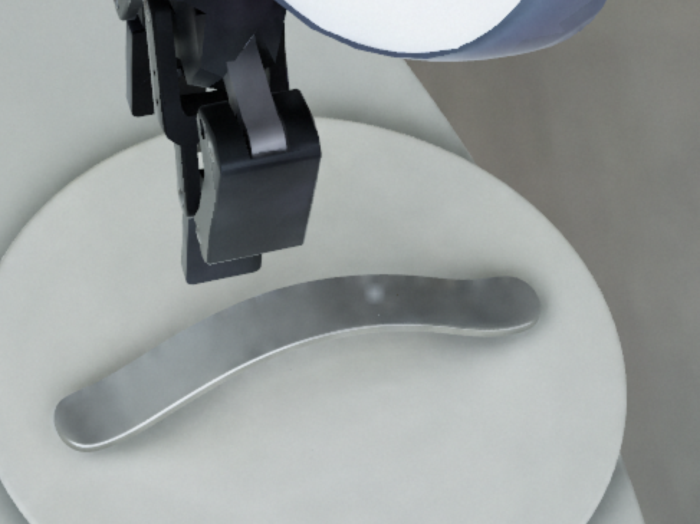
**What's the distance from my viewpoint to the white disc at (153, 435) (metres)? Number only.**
1.3

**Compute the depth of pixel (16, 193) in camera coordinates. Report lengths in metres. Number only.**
1.3

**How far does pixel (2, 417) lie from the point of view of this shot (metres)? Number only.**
1.3

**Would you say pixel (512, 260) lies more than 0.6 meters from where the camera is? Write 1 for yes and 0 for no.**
1

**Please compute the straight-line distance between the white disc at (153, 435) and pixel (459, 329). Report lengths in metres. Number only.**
0.1

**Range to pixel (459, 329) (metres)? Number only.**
1.3

